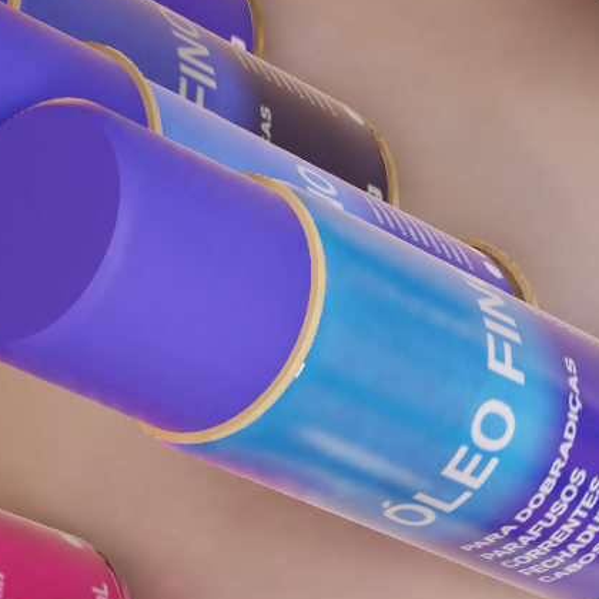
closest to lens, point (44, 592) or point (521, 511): point (521, 511)
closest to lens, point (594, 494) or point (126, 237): point (126, 237)
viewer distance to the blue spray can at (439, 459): 27 inches
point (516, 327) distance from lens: 28 inches
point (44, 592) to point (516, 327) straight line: 7 inches
